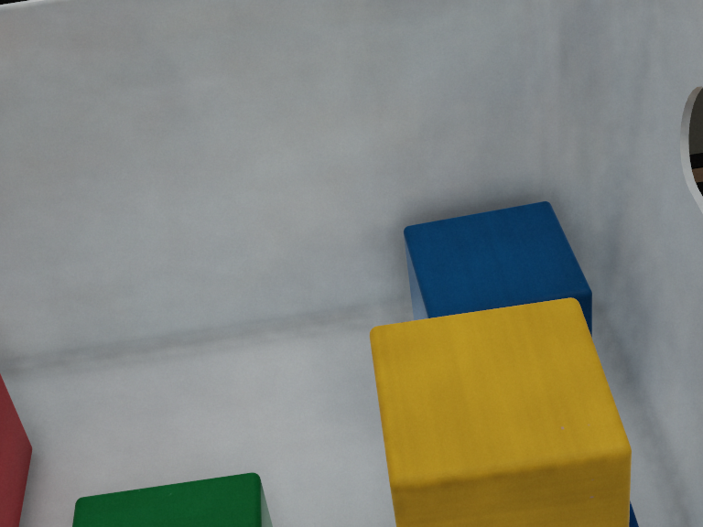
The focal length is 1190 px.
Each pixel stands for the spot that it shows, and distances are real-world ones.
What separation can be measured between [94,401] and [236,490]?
74 millimetres

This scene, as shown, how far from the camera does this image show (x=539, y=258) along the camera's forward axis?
223 millimetres

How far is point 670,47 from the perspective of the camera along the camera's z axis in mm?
206

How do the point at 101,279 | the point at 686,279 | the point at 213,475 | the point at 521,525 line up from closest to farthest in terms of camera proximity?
1. the point at 521,525
2. the point at 686,279
3. the point at 213,475
4. the point at 101,279

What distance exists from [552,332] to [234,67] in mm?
96

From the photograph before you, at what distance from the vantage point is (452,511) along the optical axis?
14.9cm

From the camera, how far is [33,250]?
0.25m

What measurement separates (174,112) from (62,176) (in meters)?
0.03

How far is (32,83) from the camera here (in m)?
0.23

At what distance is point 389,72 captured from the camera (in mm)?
232

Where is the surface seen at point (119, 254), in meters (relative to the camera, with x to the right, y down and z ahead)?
(-0.049, -0.002, 0.249)

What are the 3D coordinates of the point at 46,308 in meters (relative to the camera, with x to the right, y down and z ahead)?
(-0.065, 0.010, 0.255)

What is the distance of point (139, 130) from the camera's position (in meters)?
0.23

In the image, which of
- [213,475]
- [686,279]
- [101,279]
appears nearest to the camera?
[686,279]

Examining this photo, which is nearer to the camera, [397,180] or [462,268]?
[462,268]

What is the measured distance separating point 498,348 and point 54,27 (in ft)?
0.37

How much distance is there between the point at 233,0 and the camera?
0.22m

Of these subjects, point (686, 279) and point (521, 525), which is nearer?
point (521, 525)

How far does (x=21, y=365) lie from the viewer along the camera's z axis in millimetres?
261

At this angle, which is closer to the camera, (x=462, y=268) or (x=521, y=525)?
(x=521, y=525)

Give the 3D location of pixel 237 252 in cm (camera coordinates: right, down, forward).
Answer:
(-2.4, -0.2, 25.1)

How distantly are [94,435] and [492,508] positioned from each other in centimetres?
11.8

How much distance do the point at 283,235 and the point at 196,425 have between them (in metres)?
0.04
